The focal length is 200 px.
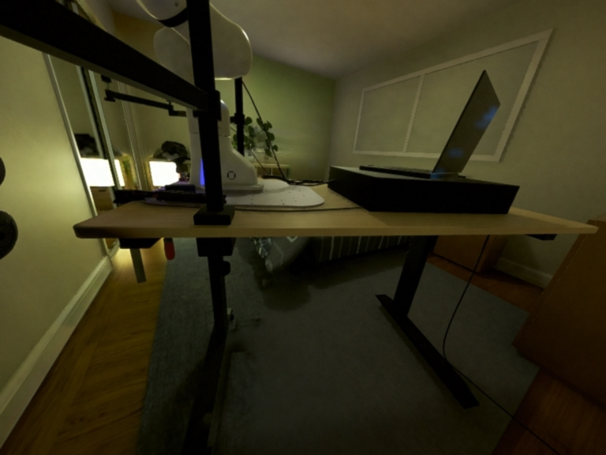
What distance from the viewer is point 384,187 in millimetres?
494

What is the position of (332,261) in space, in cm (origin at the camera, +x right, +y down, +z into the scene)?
(25.9, 30.0, 171.1)

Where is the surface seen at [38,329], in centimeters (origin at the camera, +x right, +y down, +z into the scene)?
(-115.7, 44.7, 85.4)

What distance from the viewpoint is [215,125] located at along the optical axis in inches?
12.36

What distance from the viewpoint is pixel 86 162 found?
1.54 meters

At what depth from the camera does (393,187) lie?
49.9cm

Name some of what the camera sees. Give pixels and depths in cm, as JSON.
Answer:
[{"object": "laptop", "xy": [463, 137], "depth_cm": 55.3}]

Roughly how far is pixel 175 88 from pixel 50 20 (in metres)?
0.11

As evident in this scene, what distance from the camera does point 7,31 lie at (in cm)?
10.0

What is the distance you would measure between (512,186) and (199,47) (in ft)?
2.72

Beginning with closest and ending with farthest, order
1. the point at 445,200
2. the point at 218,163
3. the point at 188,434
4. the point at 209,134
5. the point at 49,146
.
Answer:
the point at 209,134 < the point at 218,163 < the point at 445,200 < the point at 188,434 < the point at 49,146

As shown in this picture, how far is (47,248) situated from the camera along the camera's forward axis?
37.79 inches

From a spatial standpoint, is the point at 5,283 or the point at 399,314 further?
the point at 399,314

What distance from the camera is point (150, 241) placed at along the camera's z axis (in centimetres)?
35.9

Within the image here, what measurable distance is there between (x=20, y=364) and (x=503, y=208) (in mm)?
1816

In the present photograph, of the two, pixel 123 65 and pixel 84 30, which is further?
pixel 123 65

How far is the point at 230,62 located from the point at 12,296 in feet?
3.92

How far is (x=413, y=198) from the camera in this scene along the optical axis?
20.58 inches
